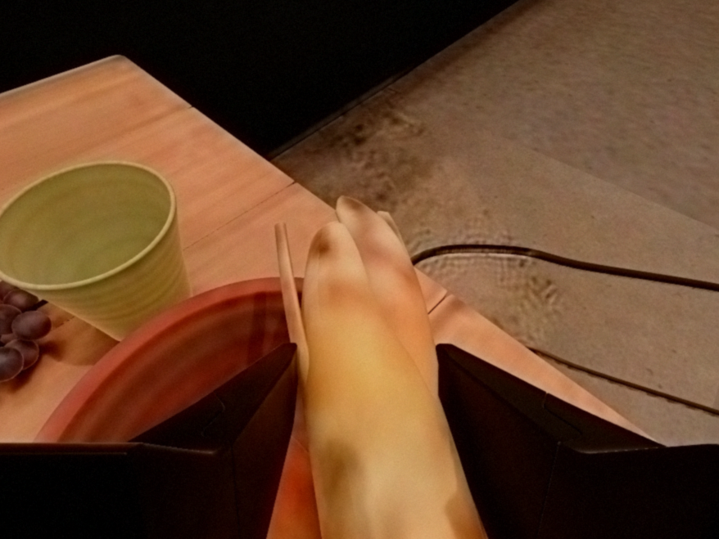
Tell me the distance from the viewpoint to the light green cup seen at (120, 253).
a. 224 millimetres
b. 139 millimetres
a
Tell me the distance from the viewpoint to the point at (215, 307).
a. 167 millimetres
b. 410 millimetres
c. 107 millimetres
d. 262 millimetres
a
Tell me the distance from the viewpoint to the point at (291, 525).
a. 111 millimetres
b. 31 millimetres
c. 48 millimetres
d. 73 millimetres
a
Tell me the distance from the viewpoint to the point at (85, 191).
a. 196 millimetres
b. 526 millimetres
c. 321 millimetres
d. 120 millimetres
a
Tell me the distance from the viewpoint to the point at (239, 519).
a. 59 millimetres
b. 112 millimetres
a
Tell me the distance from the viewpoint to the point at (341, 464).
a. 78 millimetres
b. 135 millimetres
a
